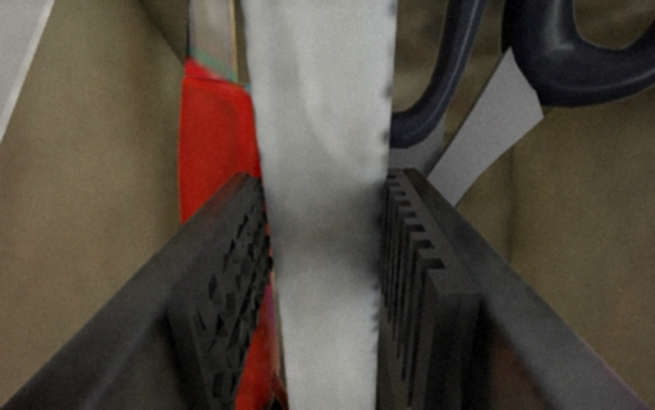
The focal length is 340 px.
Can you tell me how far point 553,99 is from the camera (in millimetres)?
84

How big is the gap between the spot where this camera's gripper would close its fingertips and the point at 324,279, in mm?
12

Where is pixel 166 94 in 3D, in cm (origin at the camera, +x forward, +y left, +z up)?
(13.7, 6.5, 4.5)

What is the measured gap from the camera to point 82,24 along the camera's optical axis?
0.092 metres

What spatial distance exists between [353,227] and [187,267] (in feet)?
0.116

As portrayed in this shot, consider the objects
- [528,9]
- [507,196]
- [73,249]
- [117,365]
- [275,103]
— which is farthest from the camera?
[507,196]

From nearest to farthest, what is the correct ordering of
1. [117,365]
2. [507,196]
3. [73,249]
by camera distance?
[117,365], [73,249], [507,196]

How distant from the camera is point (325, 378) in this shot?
0.087 meters

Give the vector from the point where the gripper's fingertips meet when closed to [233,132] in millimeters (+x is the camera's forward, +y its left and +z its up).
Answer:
(20, 25, 24)

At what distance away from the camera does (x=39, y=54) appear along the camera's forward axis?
0.081m

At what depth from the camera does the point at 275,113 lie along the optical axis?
5.6 cm

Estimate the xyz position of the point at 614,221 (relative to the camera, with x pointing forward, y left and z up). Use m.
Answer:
(0.099, -0.084, -0.005)

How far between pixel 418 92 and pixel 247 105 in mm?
81

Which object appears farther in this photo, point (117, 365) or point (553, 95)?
point (553, 95)

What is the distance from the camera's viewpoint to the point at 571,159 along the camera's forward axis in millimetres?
123

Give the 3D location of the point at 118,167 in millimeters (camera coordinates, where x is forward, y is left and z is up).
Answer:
(114, 70, 13)

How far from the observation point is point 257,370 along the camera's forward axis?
118 millimetres

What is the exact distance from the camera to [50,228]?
0.297ft

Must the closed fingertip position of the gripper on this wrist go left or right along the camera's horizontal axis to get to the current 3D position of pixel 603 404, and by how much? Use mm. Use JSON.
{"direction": "right", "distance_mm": 18}

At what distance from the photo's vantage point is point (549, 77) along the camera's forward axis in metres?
0.082

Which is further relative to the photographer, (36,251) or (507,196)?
(507,196)

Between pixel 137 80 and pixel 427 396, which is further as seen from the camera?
pixel 137 80

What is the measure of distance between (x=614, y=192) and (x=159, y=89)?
0.159m

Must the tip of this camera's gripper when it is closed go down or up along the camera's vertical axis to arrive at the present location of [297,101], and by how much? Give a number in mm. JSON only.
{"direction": "up", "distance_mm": 21}

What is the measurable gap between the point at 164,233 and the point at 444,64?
0.426 ft

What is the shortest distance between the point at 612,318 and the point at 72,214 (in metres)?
0.157
